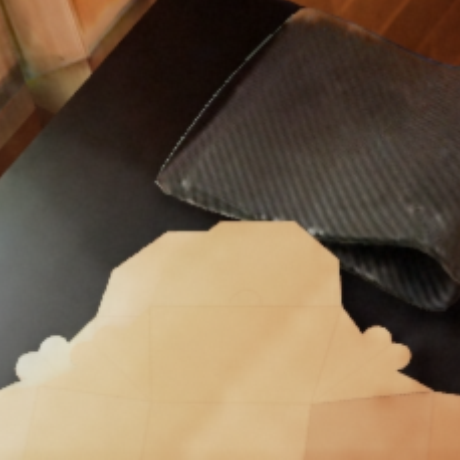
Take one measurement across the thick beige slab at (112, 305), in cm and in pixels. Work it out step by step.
Real size ≈ 14.3 cm
Edge pixels: (27, 387), (190, 231)
Size in the image = √((190 - 27)² + (387 - 231)²) = 226 px
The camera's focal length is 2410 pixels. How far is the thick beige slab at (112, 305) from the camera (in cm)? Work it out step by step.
Depth = focal length · real size / size in the image = 2410 · 14.3 / 226 = 152.5 cm
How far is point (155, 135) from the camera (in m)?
1.61
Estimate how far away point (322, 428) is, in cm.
140.2
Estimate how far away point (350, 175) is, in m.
1.54
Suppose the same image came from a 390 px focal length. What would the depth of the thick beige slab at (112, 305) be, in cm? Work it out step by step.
Depth = focal length · real size / size in the image = 390 · 14.3 / 226 = 24.7 cm
